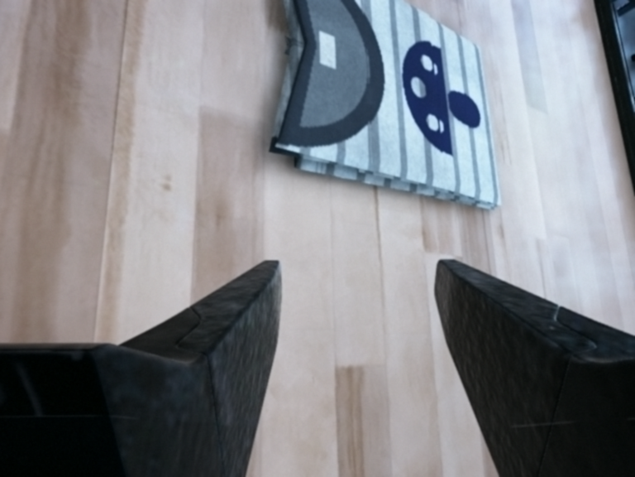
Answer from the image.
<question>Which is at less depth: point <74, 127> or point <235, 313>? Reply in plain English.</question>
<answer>Of point <74, 127> and point <235, 313>, the one in front from the camera's view is point <235, 313>.</answer>
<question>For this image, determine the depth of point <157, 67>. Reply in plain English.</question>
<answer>The distance from the camera to point <157, 67> comes out to 24.0 cm.</answer>
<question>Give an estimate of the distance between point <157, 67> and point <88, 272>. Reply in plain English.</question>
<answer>The straight-line distance between point <157, 67> and point <88, 272> is 12.1 cm.</answer>
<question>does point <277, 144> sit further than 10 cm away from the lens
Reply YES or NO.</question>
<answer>YES</answer>
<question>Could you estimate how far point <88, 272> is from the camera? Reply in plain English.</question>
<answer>In this image, the depth of point <88, 272> is roughly 20.0 cm.</answer>
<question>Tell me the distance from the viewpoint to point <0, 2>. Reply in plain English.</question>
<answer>Judging by eye, point <0, 2> is 20.4 cm from the camera.</answer>
